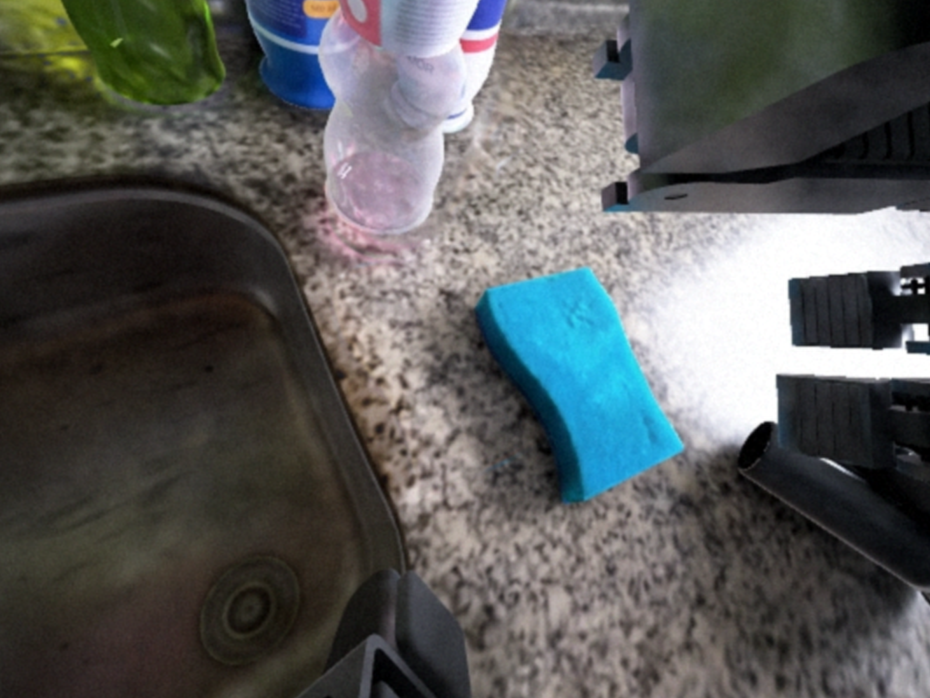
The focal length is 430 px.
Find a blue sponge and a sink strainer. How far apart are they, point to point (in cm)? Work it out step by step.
Blue sponge: pixel (577, 385), depth ≈ 21.8 cm
Sink strainer: pixel (263, 597), depth ≈ 26.4 cm
Gap in the image plane ≈ 23.3 cm
Depth gap = 26.4 - 21.8 = 4.6 cm
Straight-line distance = sqrt(gap in the image plane^2 + depth gap^2) = sqrt(23.3^2 + 4.6^2) = 23.7 cm
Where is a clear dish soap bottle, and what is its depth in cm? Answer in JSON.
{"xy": [392, 49], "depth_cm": 16.0}
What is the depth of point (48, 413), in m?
0.29
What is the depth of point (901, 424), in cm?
11.4
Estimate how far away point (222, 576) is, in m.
0.27
